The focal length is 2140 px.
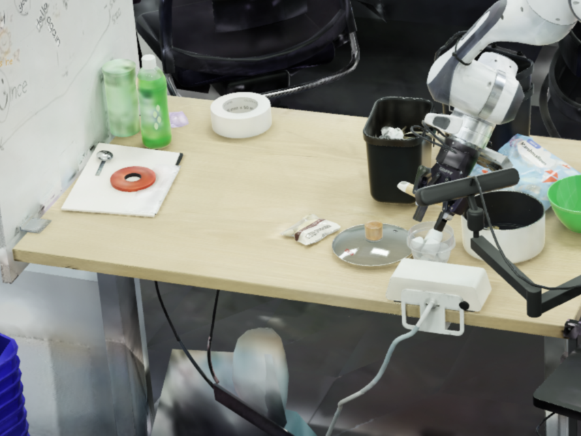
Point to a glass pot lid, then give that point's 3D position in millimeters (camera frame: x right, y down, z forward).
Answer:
(357, 251), at (133, 67, 4220)

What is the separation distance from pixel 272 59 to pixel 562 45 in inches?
31.41

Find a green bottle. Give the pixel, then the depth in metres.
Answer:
(158, 129), 4.680 metres

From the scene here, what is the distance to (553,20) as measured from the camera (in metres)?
3.82

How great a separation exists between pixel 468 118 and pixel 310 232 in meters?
0.43

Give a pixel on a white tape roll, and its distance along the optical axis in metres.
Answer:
[227, 120], 4.706 metres

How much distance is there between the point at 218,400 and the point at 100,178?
0.54 m

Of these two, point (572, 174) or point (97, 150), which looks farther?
point (97, 150)

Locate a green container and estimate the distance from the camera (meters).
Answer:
[118,86], 4.704 meters

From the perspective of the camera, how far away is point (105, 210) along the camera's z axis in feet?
14.64

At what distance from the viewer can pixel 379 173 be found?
14.345ft

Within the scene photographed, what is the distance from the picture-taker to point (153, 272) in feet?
13.96

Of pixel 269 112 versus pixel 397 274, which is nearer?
pixel 397 274

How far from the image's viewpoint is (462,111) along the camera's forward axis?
4.10m

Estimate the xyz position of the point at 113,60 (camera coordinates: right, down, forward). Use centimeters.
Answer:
(-39.3, -34.9, 474.3)

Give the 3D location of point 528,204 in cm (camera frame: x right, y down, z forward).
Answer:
(47.6, -2.7, 426.6)

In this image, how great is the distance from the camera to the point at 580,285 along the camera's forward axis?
3373mm

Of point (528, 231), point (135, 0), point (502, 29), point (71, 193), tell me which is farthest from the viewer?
point (135, 0)

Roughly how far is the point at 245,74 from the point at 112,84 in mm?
1073

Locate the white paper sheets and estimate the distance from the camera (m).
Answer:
(102, 197), 4.509 m

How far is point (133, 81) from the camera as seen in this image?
471.6cm

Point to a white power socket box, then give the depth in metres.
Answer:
[426,275], 4.055 metres

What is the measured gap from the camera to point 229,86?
19.229ft
